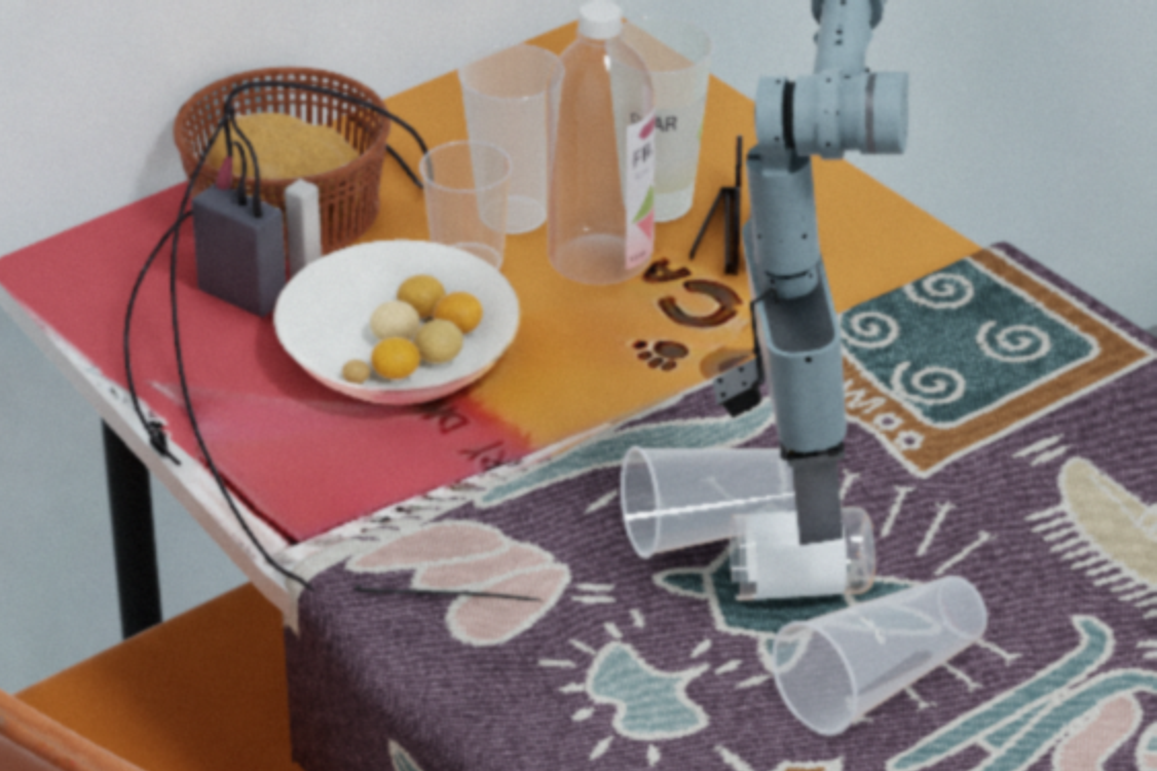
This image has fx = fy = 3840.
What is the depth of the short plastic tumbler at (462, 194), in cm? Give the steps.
Physical span ≈ 8.9 cm
Edges: (458, 248), (467, 139)
Apparent span = √((467 − 458)² + (248 − 139)²) = 109 px
Depth = focal length × physical span ÷ apparent span = 3840 × 8.9 ÷ 109 = 313.5 cm
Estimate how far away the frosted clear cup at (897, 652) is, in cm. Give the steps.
Physical span ≈ 15.0 cm
Edges: (778, 688), (986, 627)
Apparent span = √((986 − 778)² + (688 − 627)²) = 217 px
Depth = focal length × physical span ÷ apparent span = 3840 × 15.0 ÷ 217 = 265.4 cm
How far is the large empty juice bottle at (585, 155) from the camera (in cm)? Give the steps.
Physical span ≈ 8.3 cm
Edges: (547, 155), (655, 155)
Apparent span = 655 − 547 = 108 px
Depth = focal length × physical span ÷ apparent span = 3840 × 8.3 ÷ 108 = 295.1 cm
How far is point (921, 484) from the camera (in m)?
2.79
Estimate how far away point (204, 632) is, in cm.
304.5
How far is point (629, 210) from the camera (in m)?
2.97
